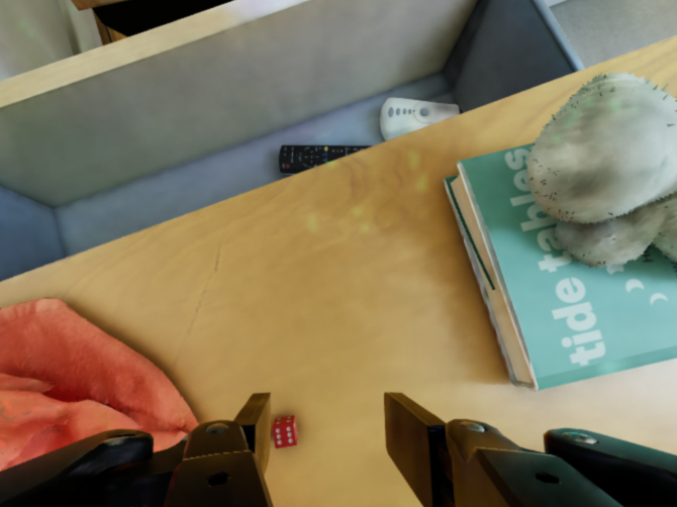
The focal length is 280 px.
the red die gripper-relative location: left: 21 mm, down: 33 mm, forward: 80 mm
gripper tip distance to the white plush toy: 168 mm
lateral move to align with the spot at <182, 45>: left: 141 mm
